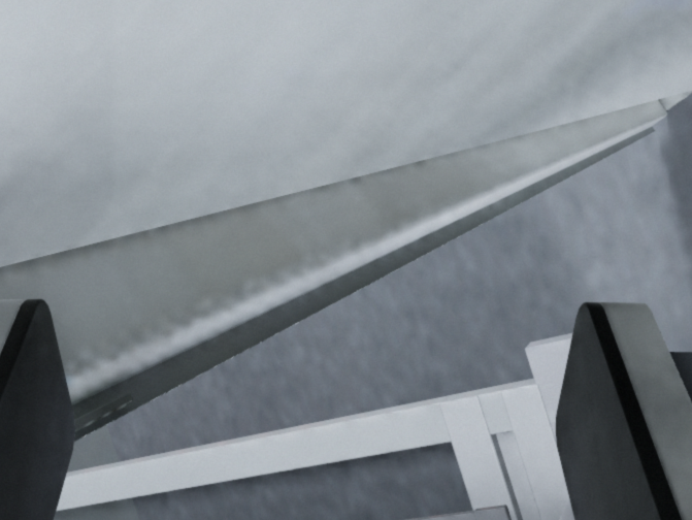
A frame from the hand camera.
Pick the nearer of the spot at pixel (138, 397) and the spot at pixel (188, 460). Format: JSON Answer: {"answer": "spot at pixel (138, 397)"}
The spot at pixel (420, 377) is less than 280 cm from camera, true? Format: JSON Answer: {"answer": true}
Is the spot at pixel (228, 473) more in the foreground than the spot at pixel (69, 401)? Format: JSON Answer: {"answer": false}
Please report the distance between the lens and the spot at pixel (281, 72). Use cm. Format: JSON Answer: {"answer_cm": 7.9}
Please report the distance between the lens and the spot at pixel (530, 297). Use cm. Format: JSON Answer: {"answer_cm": 108.4}
how far is it the spot at pixel (420, 377) to the spot at pixel (281, 72)
Use cm. Format: JSON Answer: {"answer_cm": 110.1}
Could you tell me how far apart the spot at pixel (530, 297) and the spot at pixel (69, 401) really are? Use cm. Format: JSON Answer: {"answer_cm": 101.6}
